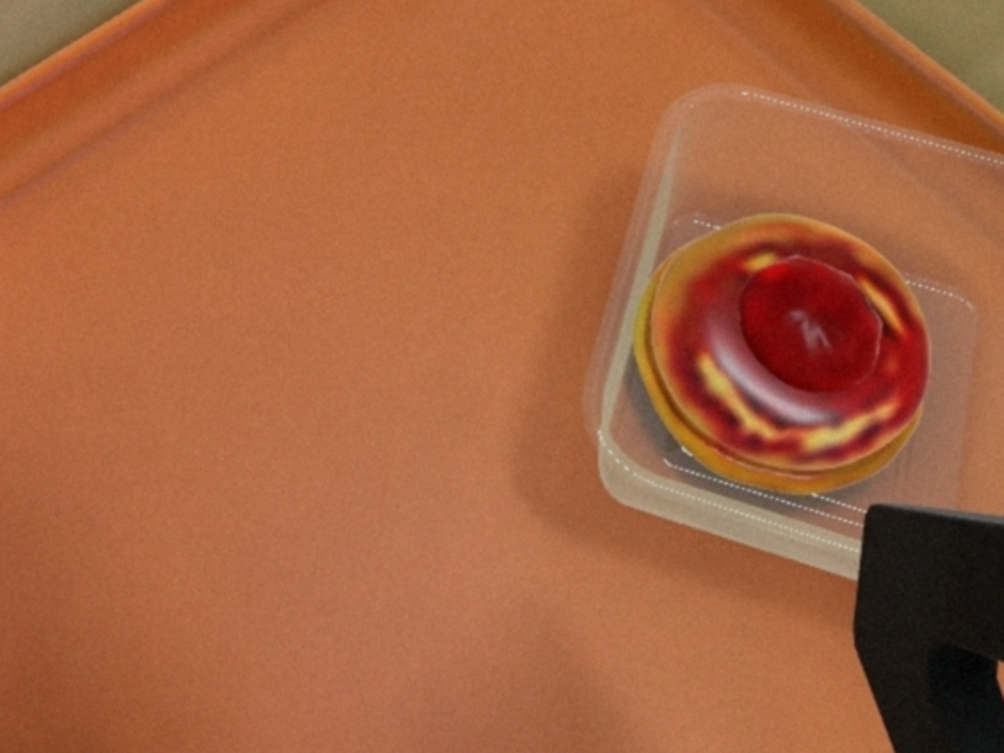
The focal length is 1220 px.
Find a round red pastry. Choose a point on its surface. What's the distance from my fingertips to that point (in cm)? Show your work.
Where the fingertips would meet: at (375, 571), depth ≈ 11.3 cm
Round red pastry: at (757, 385), depth ≈ 17.8 cm
Forward = object depth − fingertip depth = 17.8 − 11.3 = 6.5 cm
Right of the fingertips ≈ 5.5 cm
Down from the fingertips ≈ -1.1 cm
Total distance = √(forward² + right² + down²) = √(6.5² + 5.5² + (-1.1)²) = 8.6 cm
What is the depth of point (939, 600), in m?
0.096
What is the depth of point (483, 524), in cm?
18.7
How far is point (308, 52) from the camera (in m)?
0.229
